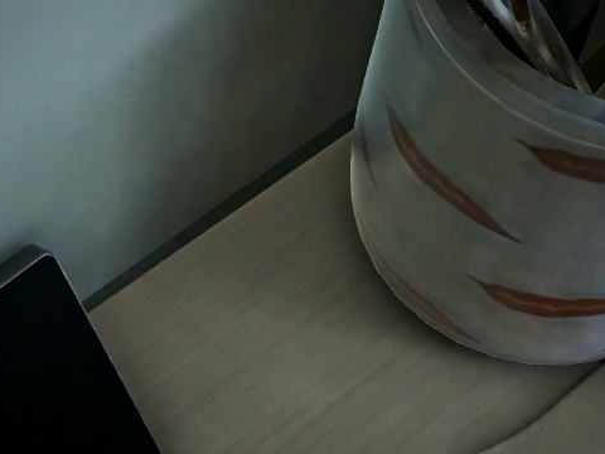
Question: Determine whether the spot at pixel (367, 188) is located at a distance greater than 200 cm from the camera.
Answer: No

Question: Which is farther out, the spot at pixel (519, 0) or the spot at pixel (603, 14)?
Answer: spot at pixel (603, 14)

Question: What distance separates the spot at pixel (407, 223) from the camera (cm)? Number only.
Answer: 87

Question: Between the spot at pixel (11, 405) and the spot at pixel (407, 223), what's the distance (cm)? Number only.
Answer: 14

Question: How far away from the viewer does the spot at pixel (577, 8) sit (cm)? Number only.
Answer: 85

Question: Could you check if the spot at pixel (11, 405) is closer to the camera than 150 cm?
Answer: Yes

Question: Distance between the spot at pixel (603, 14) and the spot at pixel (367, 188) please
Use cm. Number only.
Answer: 12

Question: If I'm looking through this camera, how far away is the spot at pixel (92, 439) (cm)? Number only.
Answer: 85

